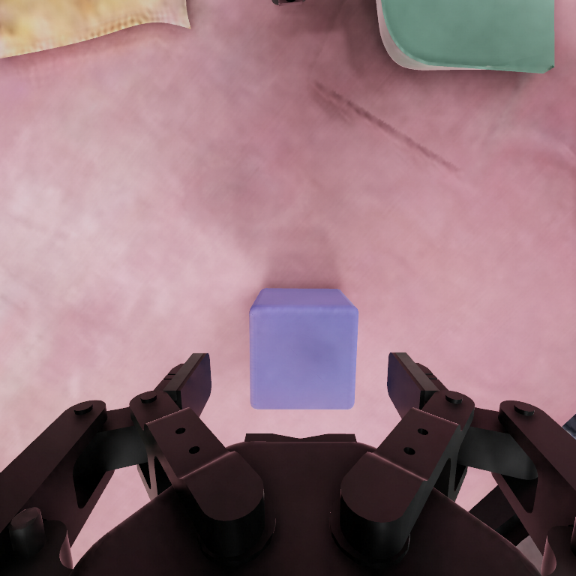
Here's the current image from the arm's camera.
- Judging from the image, how far is the spot at pixel (464, 61) from the blue cube at (323, 344)? In inches, please.
- ~8.8 in
- Estimate the camera's range to the blue cube at (323, 344). In inches, please.
- ~7.6 in
- how far away is the spot at pixel (19, 8) from the camera in this shot
In inches, please.
- ~8.3 in
- For this image, determine the depth of the spot at pixel (388, 467). In inches, please.
- ~2.5 in
- How far does the spot at pixel (272, 474) lie from the point of view of this shot? In inches, please.
- ~2.8 in
- I'd like the distance from the camera to the spot at pixel (464, 61). In inches, please.
- ~8.6 in
- How far does the spot at pixel (19, 8) sit from the spot at pixel (272, 474)? In inches, please.
- ~12.9 in
